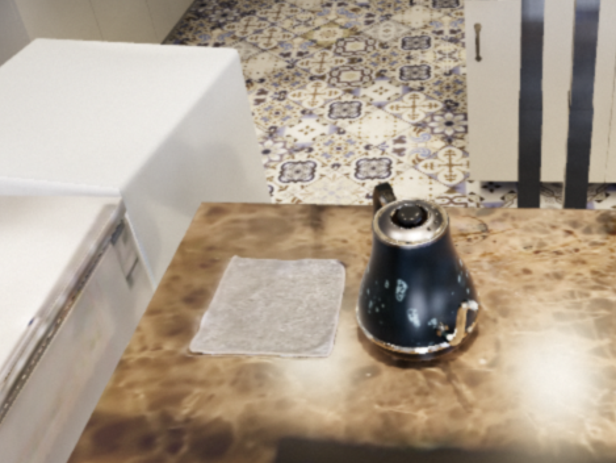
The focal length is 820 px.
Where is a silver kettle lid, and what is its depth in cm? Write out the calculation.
Pixel: (414, 224)
Edges: (376, 222), (443, 222)
Apparent size = 443 − 376 = 67 px
Real size ≈ 7.9 cm
Depth = focal length × real size / apparent size = 820 × 7.9 / 67 = 96.7 cm
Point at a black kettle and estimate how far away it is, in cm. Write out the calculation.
Pixel: (427, 287)
Edges: (366, 266), (475, 282)
Apparent size = √((475 − 366)² + (282 − 266)²) = 110 px
Real size ≈ 13.8 cm
Depth = focal length × real size / apparent size = 820 × 13.8 / 110 = 102.9 cm
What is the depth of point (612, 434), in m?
0.912
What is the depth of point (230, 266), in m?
1.182
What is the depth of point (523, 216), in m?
1.225
